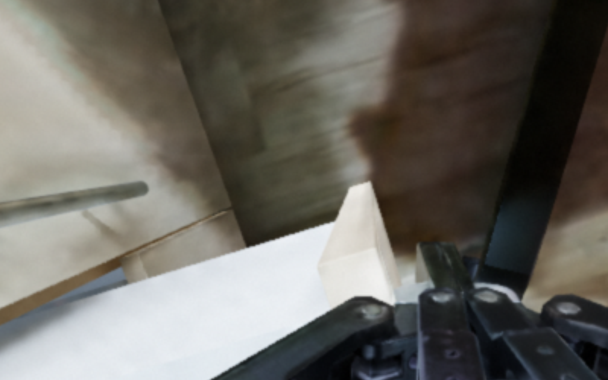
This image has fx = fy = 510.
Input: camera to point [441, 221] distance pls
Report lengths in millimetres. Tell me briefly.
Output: The distance between the lens and point [441, 221] is 819 millimetres.
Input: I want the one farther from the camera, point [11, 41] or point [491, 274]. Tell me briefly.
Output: Between point [11, 41] and point [491, 274], the one lying at greater depth is point [491, 274].
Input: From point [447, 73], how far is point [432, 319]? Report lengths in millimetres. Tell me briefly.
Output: A straight line from point [447, 73] to point [432, 319] would be 746 millimetres long.
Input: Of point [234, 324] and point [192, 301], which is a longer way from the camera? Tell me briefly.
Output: Between point [234, 324] and point [192, 301], the object deeper in the scene is point [192, 301].
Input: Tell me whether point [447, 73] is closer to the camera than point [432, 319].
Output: no
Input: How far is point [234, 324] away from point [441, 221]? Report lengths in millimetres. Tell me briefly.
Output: The estimated distance from point [441, 221] to point [234, 324] is 681 millimetres.
